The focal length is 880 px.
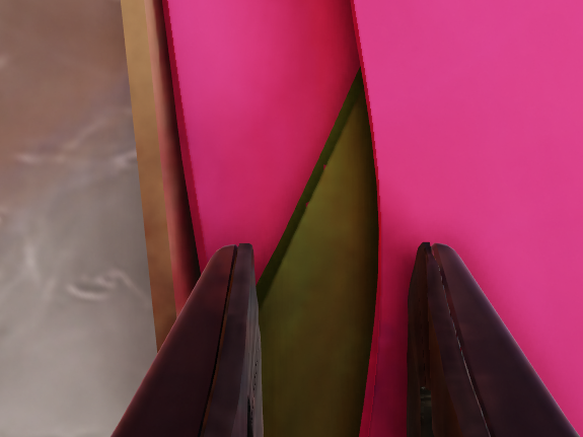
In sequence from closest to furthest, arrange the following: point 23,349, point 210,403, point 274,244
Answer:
point 210,403 → point 274,244 → point 23,349

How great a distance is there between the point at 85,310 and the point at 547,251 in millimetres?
100

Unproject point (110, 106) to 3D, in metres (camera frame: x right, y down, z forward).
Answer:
(-0.034, -0.021, 0.166)

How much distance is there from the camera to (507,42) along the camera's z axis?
0.095m

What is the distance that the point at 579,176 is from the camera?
0.095 metres

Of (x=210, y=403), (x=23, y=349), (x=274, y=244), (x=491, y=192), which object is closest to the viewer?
(x=210, y=403)

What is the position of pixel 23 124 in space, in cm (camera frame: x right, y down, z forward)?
(-5.0, -1.8, 16.7)

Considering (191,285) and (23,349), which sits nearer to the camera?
(191,285)

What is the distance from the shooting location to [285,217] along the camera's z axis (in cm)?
11.8

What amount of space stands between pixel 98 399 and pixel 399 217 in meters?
0.092

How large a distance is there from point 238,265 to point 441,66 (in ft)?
0.107

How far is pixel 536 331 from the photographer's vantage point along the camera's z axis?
9.8cm

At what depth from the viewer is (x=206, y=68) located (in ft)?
0.383

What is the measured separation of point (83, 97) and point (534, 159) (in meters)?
0.098

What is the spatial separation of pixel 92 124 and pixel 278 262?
6.4 centimetres

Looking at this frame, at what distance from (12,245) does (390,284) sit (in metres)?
0.094

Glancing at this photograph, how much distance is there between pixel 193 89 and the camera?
0.384ft

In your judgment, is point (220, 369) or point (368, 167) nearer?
point (220, 369)

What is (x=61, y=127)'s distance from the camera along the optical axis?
167 millimetres

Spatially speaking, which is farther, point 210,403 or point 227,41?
point 227,41

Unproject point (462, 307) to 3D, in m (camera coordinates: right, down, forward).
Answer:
(0.016, 0.008, 0.080)

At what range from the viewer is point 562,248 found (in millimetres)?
96

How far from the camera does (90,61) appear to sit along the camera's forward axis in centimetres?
16.6
